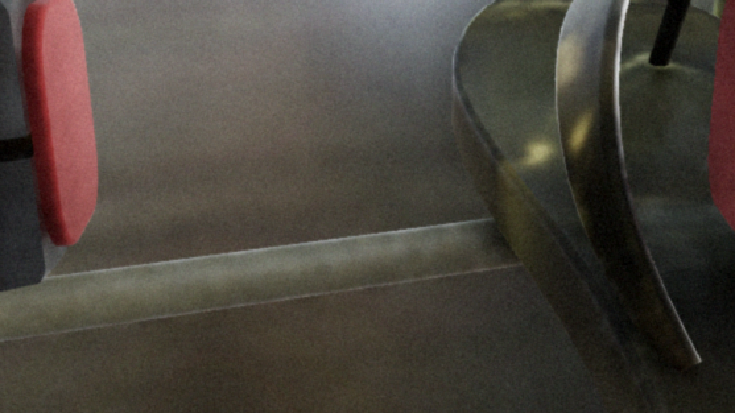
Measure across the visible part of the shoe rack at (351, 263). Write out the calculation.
Physical span ≈ 1.2 cm
Opposite edges: (253, 249), (261, 303)
Apparent span = √((261 - 253)² + (303 - 249)²) = 55 px
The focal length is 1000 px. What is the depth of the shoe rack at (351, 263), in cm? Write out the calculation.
Distance = focal length × physical span / apparent span = 1000 × 1.2 / 55 = 21.8 cm
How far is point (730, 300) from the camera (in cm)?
16.7
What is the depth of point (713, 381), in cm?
14.7
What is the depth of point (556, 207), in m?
0.198
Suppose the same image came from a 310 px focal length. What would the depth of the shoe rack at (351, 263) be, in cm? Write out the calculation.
Distance = focal length × physical span / apparent span = 310 × 1.2 / 55 = 6.8 cm
